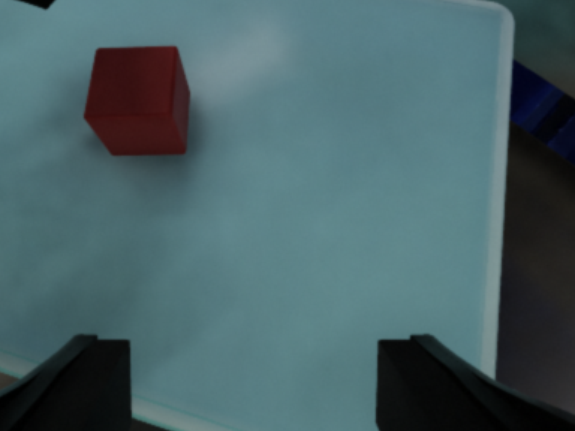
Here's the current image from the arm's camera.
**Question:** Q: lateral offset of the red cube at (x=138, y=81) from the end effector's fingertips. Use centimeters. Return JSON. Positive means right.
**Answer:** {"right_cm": -4.3}

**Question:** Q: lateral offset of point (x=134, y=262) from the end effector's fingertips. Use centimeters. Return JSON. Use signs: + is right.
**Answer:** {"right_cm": -4.6}

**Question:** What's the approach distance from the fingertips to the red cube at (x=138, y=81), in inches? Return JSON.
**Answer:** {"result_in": 2.6}

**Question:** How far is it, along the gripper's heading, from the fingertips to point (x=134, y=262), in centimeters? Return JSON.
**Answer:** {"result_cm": 6.8}

